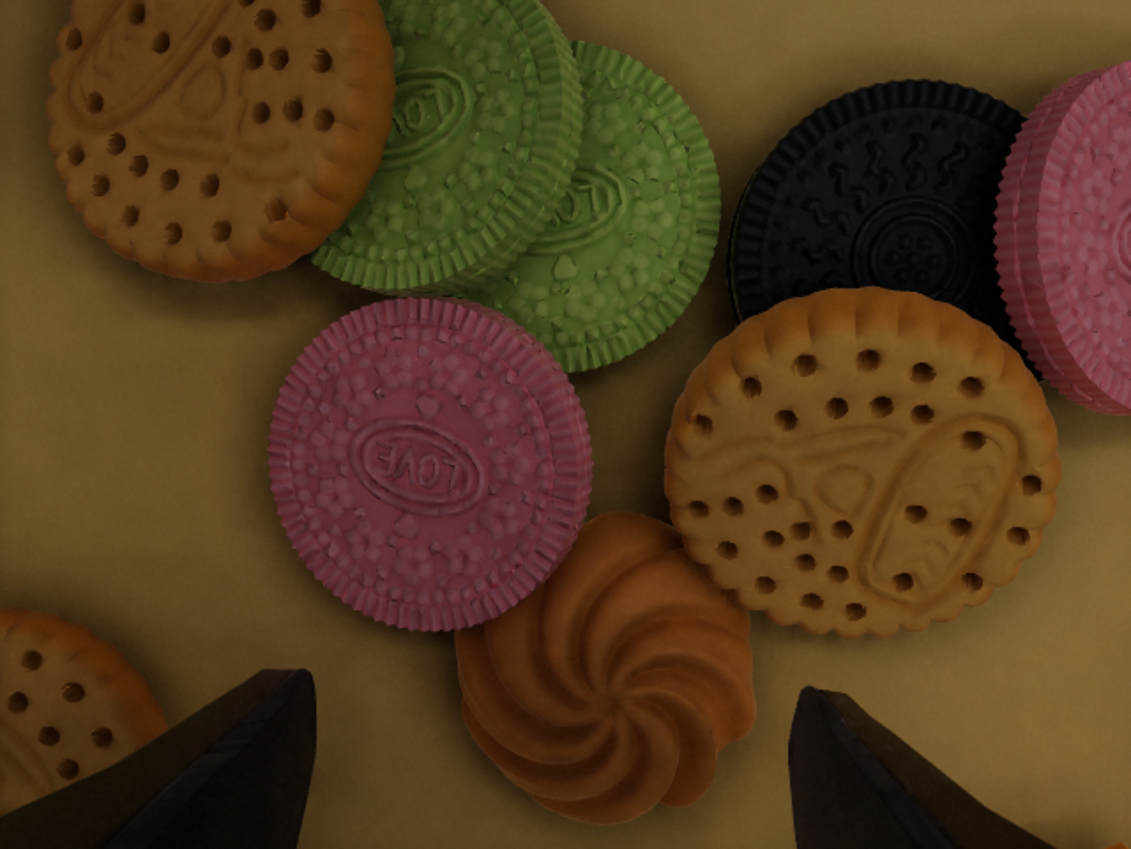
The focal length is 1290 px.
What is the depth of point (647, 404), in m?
0.18
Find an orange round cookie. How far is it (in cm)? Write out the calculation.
Location: (877, 420)
Endpoints: (664, 462), (1059, 462)
Span in pixels = 1059 - 664 = 395 px
Actual span ≈ 4.8 cm
Depth = focal length · actual span / span in pixels = 1290 · 4.8 / 395 = 15.7 cm
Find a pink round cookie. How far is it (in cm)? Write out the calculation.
Location: (409, 503)
Endpoints: (409, 297), (451, 629)
Span in pixels = √((451 - 409)² + (629 - 297)²) = 335 px
Actual span ≈ 4.4 cm
Depth = focal length · actual span / span in pixels = 1290 · 4.4 / 335 = 16.9 cm
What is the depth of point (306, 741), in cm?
14.3
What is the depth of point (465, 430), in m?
0.17
